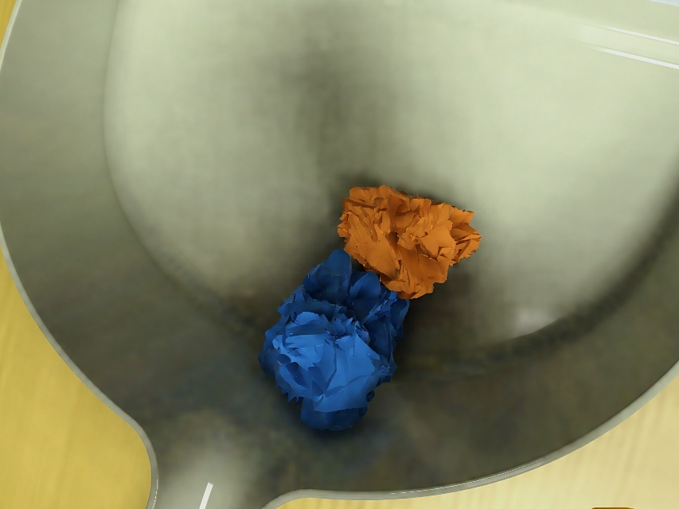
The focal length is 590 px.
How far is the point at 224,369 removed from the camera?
0.589 feet

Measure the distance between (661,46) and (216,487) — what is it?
177 mm

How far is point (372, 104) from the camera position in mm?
193

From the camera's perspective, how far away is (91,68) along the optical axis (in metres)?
0.20

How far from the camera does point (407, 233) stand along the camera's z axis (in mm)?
163

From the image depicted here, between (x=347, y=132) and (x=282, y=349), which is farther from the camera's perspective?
(x=347, y=132)

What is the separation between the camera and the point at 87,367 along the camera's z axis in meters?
0.15

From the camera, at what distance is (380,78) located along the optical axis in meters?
0.19

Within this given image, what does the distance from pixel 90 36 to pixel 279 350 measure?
128 millimetres

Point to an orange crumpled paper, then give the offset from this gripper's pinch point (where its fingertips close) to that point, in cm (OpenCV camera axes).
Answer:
(399, 232), offset (1.1, -4.9, 7.5)

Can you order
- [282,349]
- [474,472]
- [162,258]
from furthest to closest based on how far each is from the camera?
[162,258]
[282,349]
[474,472]

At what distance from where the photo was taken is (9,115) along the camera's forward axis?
174mm

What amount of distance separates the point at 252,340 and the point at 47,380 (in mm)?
86

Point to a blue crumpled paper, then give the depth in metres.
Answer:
[341,339], 0.153 metres

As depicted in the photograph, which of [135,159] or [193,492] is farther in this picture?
[135,159]

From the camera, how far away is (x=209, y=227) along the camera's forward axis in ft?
0.67

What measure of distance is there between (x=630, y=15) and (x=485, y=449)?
0.13m

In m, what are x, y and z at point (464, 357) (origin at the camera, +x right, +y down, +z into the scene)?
(0.040, 0.033, 0.187)

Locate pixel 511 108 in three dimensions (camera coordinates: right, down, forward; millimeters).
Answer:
(54, -46, 184)
